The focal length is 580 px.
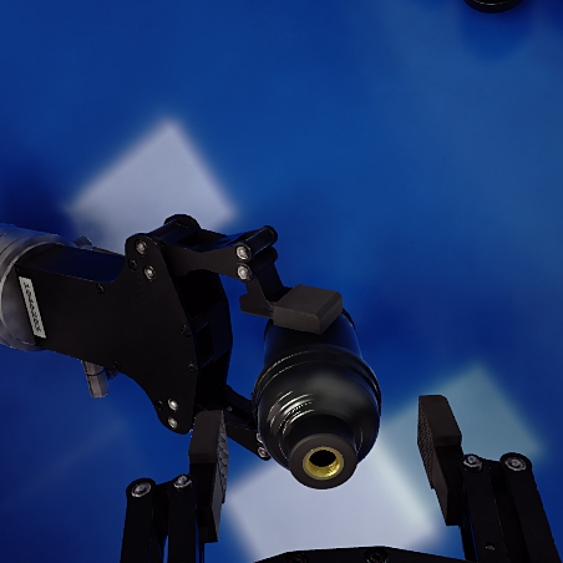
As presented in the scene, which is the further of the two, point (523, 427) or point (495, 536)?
point (523, 427)

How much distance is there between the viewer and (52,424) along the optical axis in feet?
1.22

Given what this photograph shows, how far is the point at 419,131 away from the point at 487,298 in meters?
0.10

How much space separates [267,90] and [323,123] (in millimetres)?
41

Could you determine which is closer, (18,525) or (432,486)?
(432,486)

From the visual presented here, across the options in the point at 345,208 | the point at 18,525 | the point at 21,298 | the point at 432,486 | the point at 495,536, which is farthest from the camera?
the point at 18,525

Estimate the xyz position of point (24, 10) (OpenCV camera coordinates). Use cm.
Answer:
(-17.8, -18.7, 40.2)

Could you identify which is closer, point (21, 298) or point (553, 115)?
point (21, 298)

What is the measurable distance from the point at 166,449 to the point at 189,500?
0.21m

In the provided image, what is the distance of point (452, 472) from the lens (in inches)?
5.75

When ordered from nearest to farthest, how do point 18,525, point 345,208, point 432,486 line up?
point 432,486
point 345,208
point 18,525

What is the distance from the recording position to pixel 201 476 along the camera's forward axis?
0.15 meters

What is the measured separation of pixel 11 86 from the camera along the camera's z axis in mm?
401

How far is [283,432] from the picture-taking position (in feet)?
0.56

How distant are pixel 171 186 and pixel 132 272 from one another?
0.478 ft

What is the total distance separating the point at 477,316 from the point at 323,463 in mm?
156

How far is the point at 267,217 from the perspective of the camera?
1.102 ft

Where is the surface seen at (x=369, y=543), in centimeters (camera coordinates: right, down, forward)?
(4.6, 13.6, 30.5)

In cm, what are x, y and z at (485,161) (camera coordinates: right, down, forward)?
(10.6, -6.2, 30.1)

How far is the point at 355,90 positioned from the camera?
325 millimetres

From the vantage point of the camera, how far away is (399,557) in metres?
0.12

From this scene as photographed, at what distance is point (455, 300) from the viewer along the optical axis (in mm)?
301

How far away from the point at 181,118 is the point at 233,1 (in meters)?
0.08
